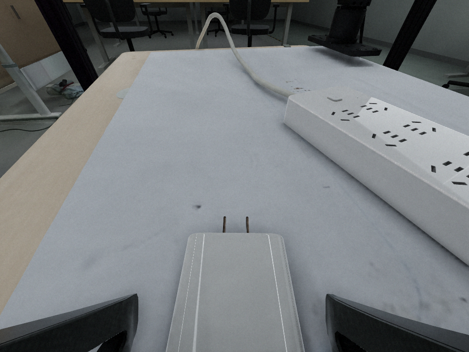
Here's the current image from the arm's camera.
Would the jaws have to travel up or down in the wrist-cam image to be aimed directly at the white power strip at (351, 123)? Return JSON.
=> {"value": "up"}
how far is pixel (118, 224) off the gripper centerline, left or right, in cm? Return JSON. Use signs: + is right.
=> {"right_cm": -7.4}
Is pixel (17, 316) left or right of the gripper, and by how much, in cm? Return JSON. Use signs: + is right.
=> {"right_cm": -10.1}
Up or down in my own frame, to aim at the white power strip cord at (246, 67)? Return JSON.
=> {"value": "up"}
gripper to the white power strip at (351, 123): go left or go right? Return JSON.
=> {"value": "right"}
Wrist camera view: which way, up or down, to aim the gripper at pixel (17, 316)? Return JSON.
=> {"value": "down"}
State the up/down offset of pixel (355, 216) from the gripper's pointing line in the gripper frame. Give it in cm. Return JSON. Count down as positive.
=> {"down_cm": -2.6}
